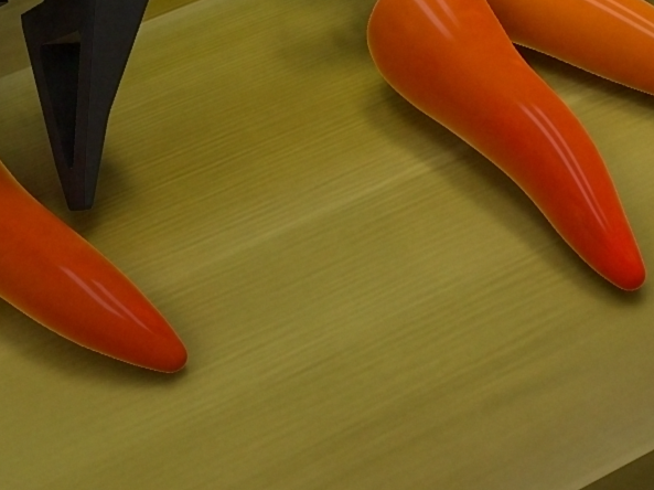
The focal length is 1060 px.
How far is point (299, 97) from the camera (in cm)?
40.7
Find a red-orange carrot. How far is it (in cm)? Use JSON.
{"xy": [440, 53], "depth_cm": 35.2}
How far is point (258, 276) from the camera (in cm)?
33.9
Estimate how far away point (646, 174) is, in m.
0.345
